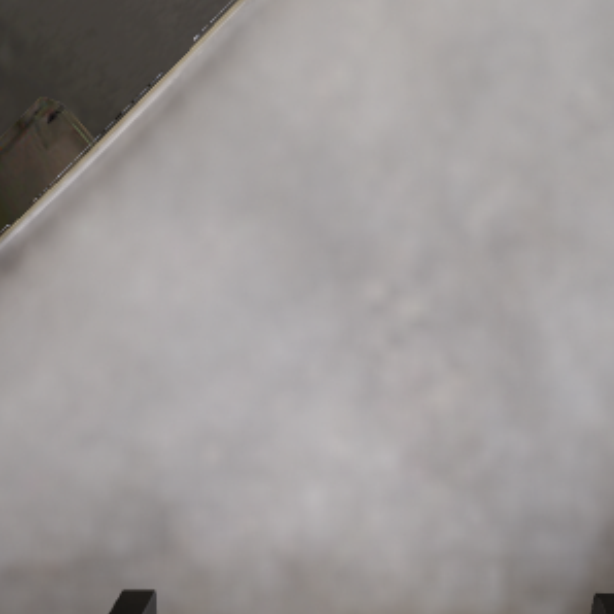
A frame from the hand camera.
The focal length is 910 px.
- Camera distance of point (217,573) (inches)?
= 9.7
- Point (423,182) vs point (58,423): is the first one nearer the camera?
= yes
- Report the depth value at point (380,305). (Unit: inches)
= 9.2
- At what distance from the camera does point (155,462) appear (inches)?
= 10.1
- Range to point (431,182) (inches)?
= 9.1
